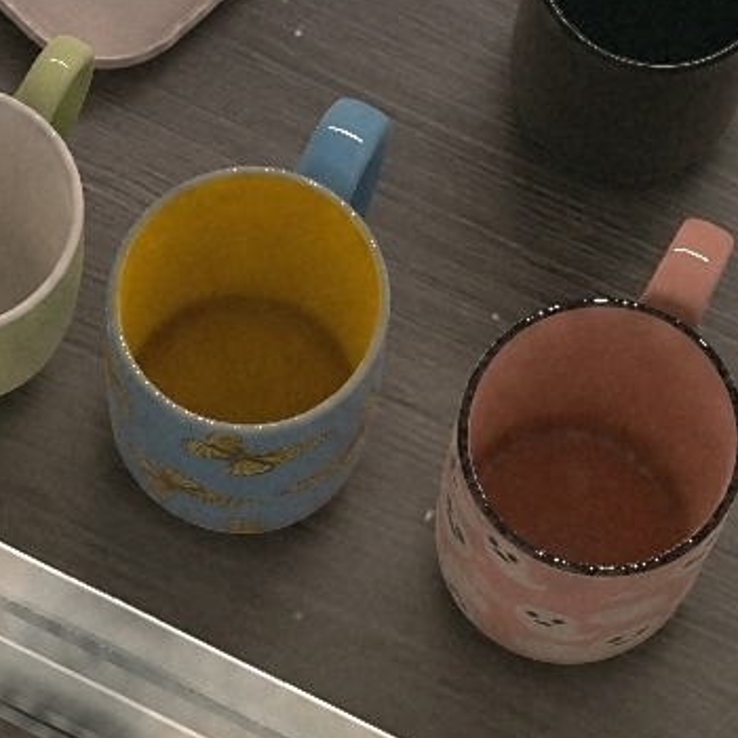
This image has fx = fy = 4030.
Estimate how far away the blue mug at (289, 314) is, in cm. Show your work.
True size ≈ 8.5 cm
Endpoints: (107, 313), (389, 316)
Apparent size = √((389 - 107)² + (316 - 313)²) = 282 px
Distance = focal length × true size / apparent size = 4030 × 8.5 / 282 = 121.5 cm
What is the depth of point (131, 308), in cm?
127.9
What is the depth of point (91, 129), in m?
1.356
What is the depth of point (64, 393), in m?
1.330
